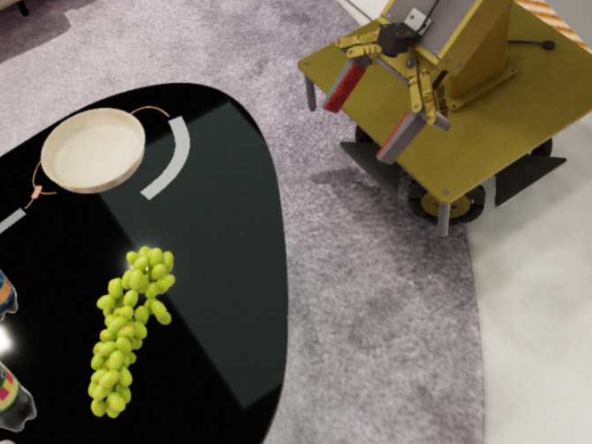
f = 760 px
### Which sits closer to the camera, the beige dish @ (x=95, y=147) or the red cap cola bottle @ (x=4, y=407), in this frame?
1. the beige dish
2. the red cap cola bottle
2. the red cap cola bottle

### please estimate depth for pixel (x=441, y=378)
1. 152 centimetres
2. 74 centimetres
1. 152 centimetres

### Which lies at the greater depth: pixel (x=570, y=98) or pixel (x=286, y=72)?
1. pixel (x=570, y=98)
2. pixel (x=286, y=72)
2. pixel (x=286, y=72)

